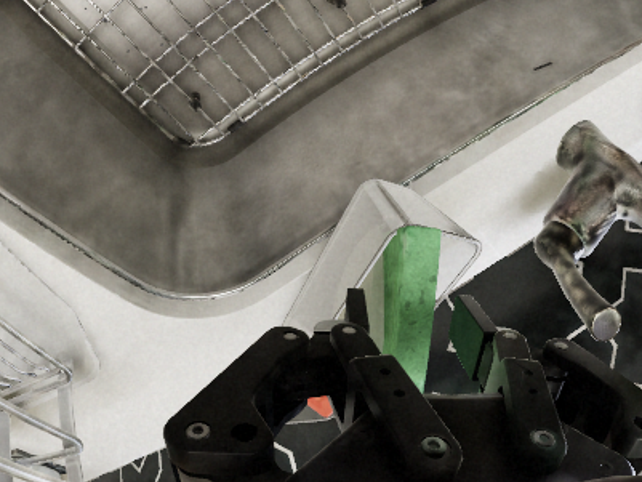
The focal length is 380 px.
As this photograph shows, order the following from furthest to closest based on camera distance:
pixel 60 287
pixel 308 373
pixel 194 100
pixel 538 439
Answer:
pixel 194 100
pixel 60 287
pixel 308 373
pixel 538 439

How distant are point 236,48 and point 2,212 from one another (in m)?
0.293

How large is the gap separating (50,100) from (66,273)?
6.58 inches

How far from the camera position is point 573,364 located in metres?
0.100

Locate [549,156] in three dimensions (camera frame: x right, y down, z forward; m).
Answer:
(0.186, -0.073, 0.271)

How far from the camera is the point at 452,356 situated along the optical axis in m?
0.322

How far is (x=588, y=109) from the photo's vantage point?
24.6 cm

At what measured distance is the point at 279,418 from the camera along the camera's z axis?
0.106m

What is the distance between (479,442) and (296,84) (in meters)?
0.404

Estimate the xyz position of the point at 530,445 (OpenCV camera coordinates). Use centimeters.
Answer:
(4.2, 4.1, 6.1)

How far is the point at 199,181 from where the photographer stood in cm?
40.9

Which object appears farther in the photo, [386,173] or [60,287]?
[386,173]

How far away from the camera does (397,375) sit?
87 millimetres

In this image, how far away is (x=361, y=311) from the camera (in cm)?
13.8

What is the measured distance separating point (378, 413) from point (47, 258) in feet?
0.771

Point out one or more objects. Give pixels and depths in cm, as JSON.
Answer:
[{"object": "sink faucet", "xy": [594, 208], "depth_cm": 21.4}]

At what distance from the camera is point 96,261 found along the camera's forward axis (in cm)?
24.6

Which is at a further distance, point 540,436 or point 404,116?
point 404,116
